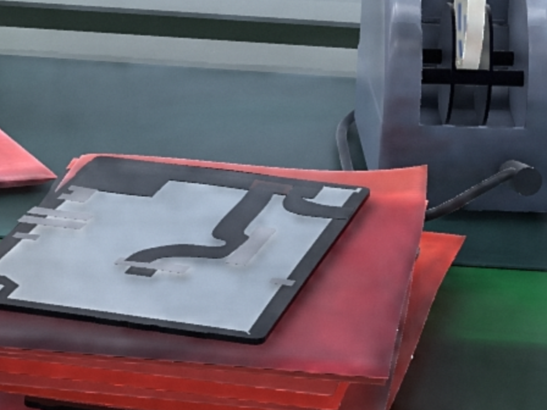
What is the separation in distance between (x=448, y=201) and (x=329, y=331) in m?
0.32

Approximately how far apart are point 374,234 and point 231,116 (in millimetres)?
449

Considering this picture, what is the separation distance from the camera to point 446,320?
1.26m

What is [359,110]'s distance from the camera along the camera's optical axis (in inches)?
61.42

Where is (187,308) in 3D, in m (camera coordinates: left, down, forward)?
(0.039, 0.047, 1.062)

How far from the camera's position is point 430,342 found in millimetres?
1233

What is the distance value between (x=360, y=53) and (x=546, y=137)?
196mm

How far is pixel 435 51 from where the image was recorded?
1.47 m

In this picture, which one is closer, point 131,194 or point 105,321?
point 105,321

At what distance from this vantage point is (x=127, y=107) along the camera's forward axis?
162.4cm

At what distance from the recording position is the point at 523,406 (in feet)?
3.79

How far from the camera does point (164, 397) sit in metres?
1.07

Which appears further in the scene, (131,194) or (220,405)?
(131,194)

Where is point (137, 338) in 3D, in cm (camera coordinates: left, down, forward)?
(6.0, 5.9, 103.2)

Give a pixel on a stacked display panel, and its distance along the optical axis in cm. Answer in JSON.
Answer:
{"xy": [194, 264], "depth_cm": 111.8}

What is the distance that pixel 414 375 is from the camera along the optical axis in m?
1.19

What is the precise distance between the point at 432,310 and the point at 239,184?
0.13m
